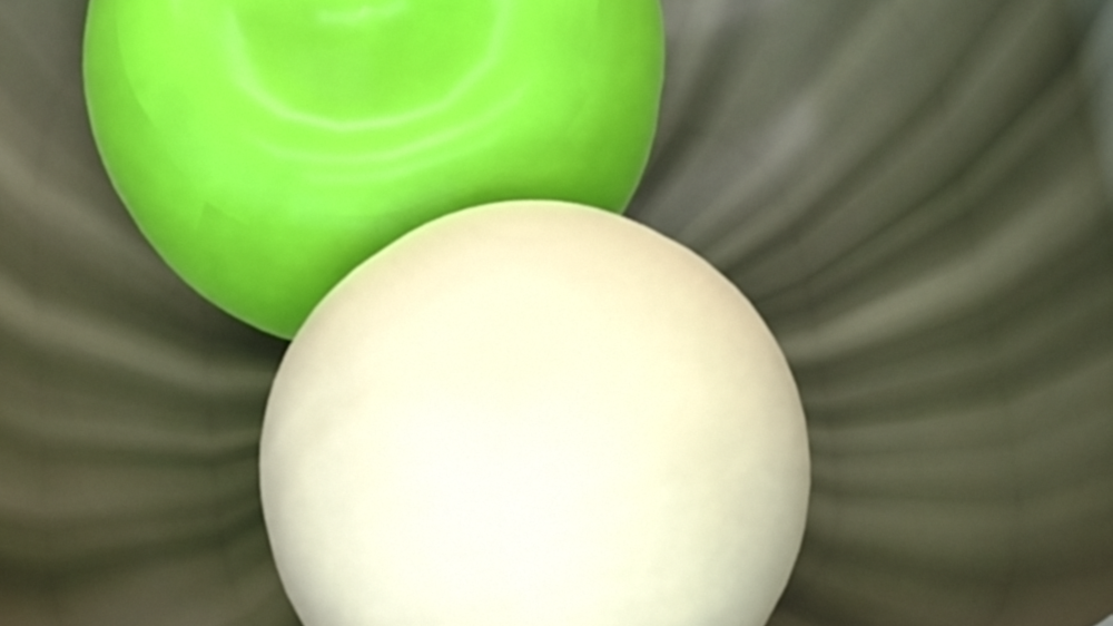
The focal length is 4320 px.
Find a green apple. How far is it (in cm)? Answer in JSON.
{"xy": [288, 36], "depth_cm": 56.1}
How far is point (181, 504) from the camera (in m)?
0.58
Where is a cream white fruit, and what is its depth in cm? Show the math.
Location: (460, 517)
Opposite edges: (260, 466), (810, 466)
Size in pixels = 810 - 260 = 550 px
Real size ≈ 6.7 cm
Distance from the camera = focal length × real size / size in pixels = 4320 × 6.7 / 550 = 52.6 cm
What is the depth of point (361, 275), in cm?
53.0
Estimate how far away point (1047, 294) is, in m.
0.57
